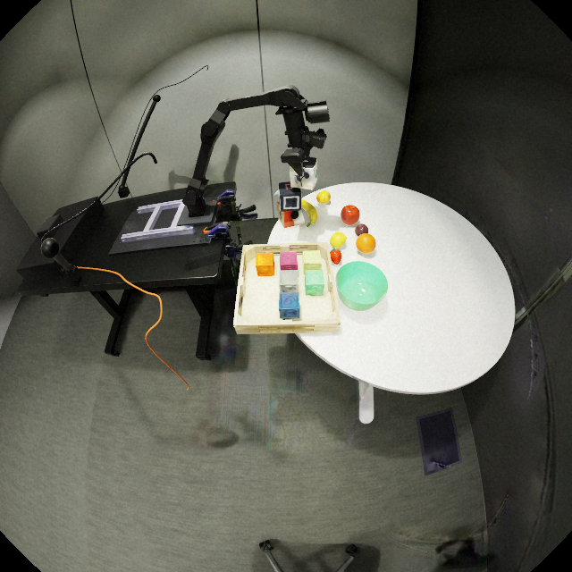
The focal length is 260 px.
Q: Checking: how far is the grey block located at (285, 277) from the point at (190, 69)? I need it in cm. Tell me briefly.
A: roughly 149.9 centimetres
Q: How far off is the grey block located at (285, 277) from whoever took this picture? I need it in cm. Tell me briefly.
A: Maybe 75.0 centimetres.
Q: What's the depth to the green bowl located at (368, 290)? I need it in cm. Tell me briefly.
A: Maybe 77.0 centimetres.
Q: Estimate the distance that separates the green block located at (318, 285) and the patterned cube located at (290, 200). I need it in cm. Answer in a sentence.
A: I'd say 33.3 centimetres.
Q: Give the depth of the patterned cube located at (290, 200) relative to the camera. I need it in cm. Tell me briefly.
A: About 87.1 centimetres from the camera.
Q: Checking: how far is the green block located at (318, 285) from my camera right now? I need it in cm. Tell me briefly.
A: 73.9 centimetres from the camera.
